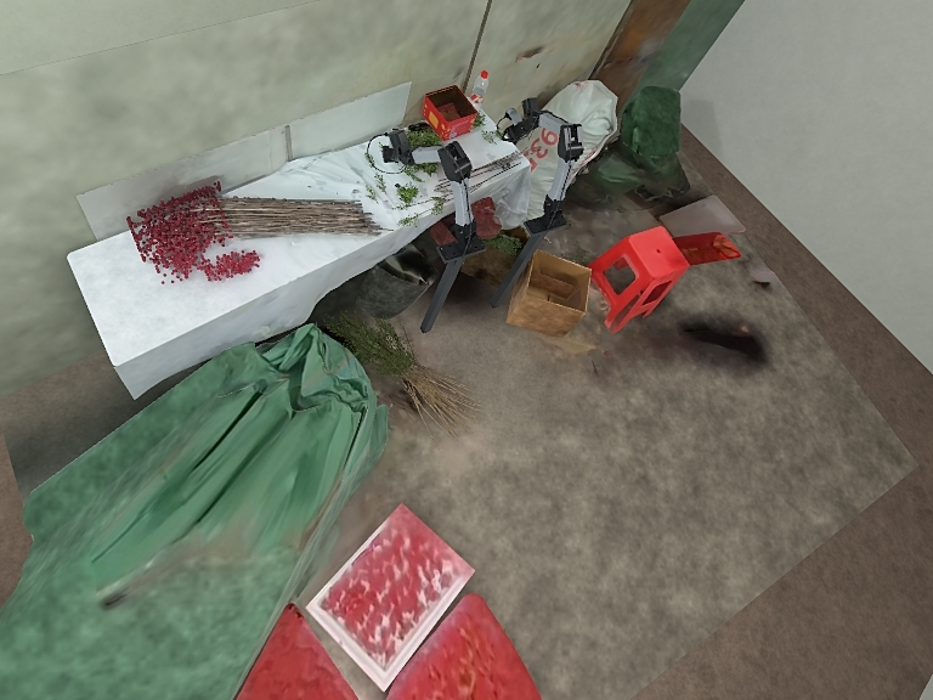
| the red plastic stool located at 639,248 real width | 0.50m |
| depth reading for the red open tin box located at 463,125 | 2.72m |
| the white board located at 293,144 z-depth | 2.34m |
| the red plastic stool located at 639,248 vs the green tarp nearer camera | the green tarp |
| the white board located at 293,144 → the red open tin box located at 463,125 length | 0.82m |
| the red open tin box located at 463,125_width | 0.21m |
